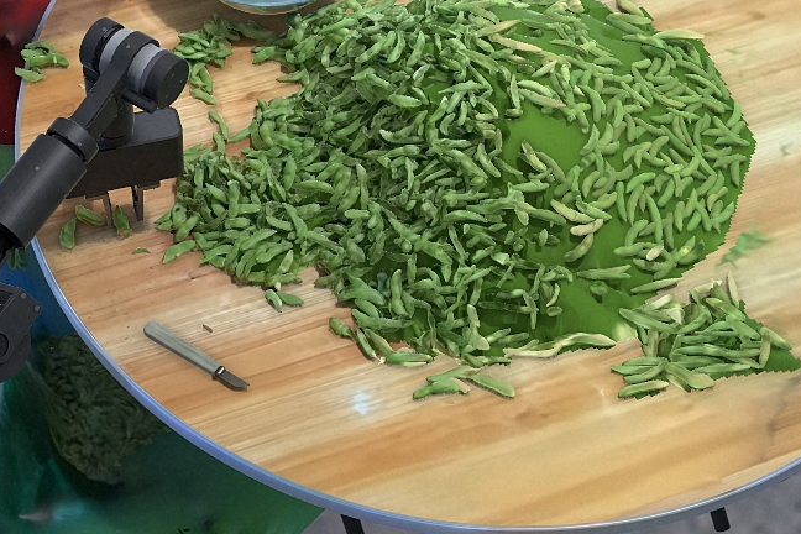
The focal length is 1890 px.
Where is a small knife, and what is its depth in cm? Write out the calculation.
Pixel: (186, 347)
Edges: (145, 325), (243, 388)
Size in the image = √((243 - 145)² + (388 - 325)²) = 117 px
Real size ≈ 13.5 cm
Distance = focal length · real size / size in the image = 1890 · 13.5 / 117 = 218.1 cm
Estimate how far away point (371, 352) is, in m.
2.083
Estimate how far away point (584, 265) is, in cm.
212.6
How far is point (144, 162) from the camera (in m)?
2.081
